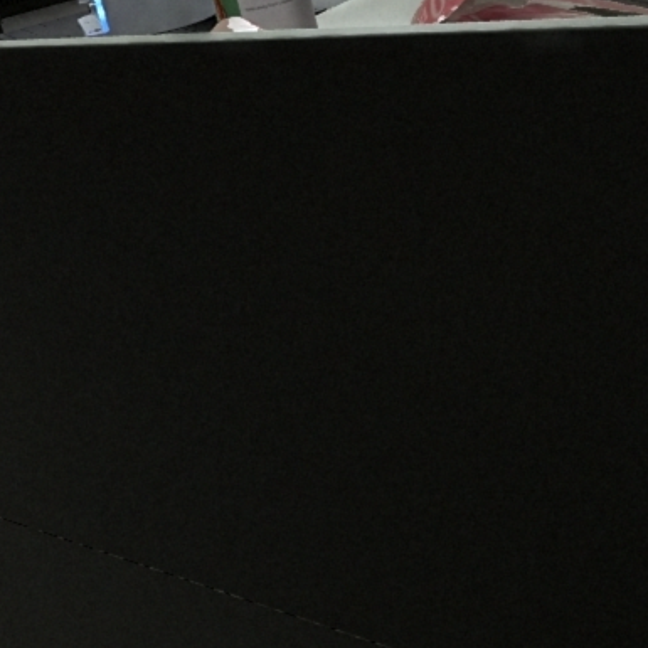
how far point 453,307 from point 10,470
Report lengths in cm. Answer in JSON. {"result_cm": 18.7}
I'd like the distance from the camera to point 453,307. Report lengths in cm. Answer in JSON. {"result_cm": 22.2}
How far back is point 10,470 relative to point 386,589, as seen by the camera (cm)? Answer in JSON. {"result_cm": 8.1}
How much further away from here is point 106,520 than point 233,123 (cm)? Answer in JSON. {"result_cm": 10.3}
Tell me the distance from the camera to point 217,135. Report lengths in cm. Answer in JSON. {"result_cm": 23.7}
Say the depth of point 239,325. Report lengths in cm. Answer in JSON. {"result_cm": 26.1}
Between point 239,325 and point 217,135, how far is it (cm)? Answer in JSON. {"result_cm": 4.6}
